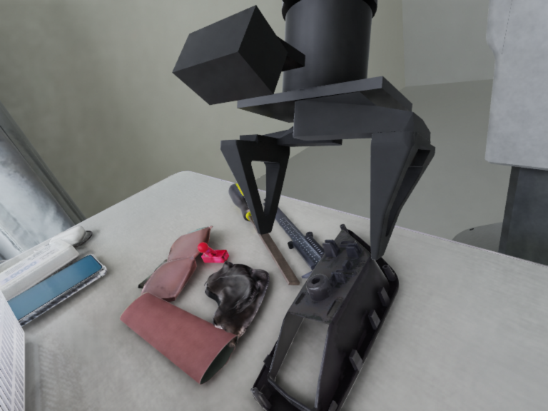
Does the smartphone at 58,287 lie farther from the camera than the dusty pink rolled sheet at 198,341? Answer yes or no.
Yes.

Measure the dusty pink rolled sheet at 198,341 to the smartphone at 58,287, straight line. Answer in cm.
Approx. 27.6 cm.

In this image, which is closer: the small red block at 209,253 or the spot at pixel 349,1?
The spot at pixel 349,1.

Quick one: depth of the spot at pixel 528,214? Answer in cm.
Approx. 33.5 cm.

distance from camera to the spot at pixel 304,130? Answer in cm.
Approx. 17.2 cm.

